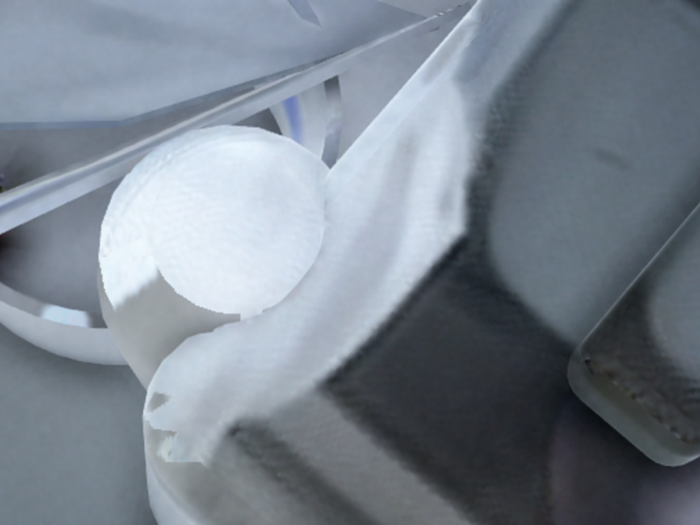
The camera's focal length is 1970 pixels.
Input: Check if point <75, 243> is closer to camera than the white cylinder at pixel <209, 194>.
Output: Nope.
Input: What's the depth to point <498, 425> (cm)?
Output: 33.8
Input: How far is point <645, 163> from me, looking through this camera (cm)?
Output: 35.2
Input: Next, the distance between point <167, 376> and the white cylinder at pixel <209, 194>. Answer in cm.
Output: 3.2
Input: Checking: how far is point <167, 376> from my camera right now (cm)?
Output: 34.1
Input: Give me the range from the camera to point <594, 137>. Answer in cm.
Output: 35.2
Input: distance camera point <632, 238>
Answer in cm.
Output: 34.8
